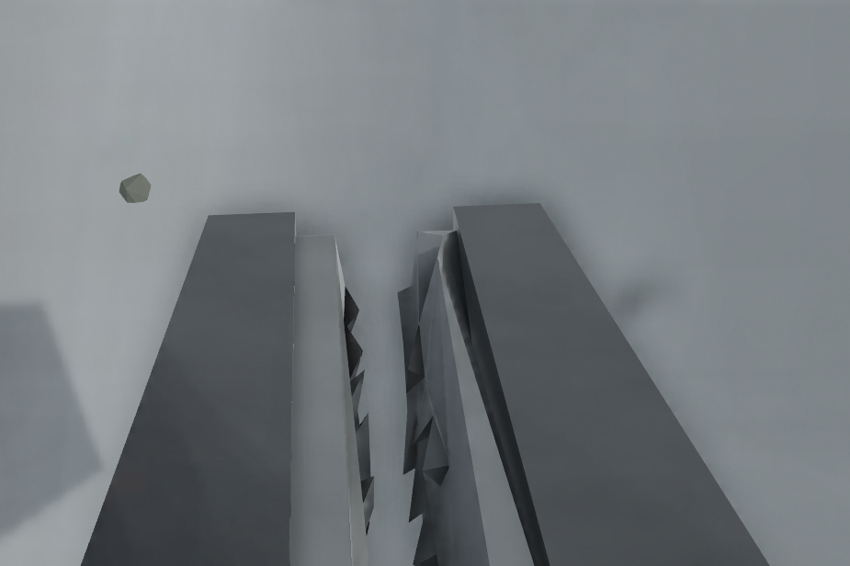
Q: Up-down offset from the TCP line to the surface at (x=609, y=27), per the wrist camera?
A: Approximately 0.3 inches up.
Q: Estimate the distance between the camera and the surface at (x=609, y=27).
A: That's 3.8 inches.
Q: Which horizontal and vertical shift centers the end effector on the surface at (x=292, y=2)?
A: I'd say 0.2 inches left and 0.4 inches up.
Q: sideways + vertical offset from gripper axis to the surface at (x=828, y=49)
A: 1.4 inches right and 0.3 inches up.
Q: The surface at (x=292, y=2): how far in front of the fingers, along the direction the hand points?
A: Close to 1.5 inches.
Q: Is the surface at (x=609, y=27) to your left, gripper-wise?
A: no
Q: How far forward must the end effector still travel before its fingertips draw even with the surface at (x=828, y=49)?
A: Approximately 1.3 inches.
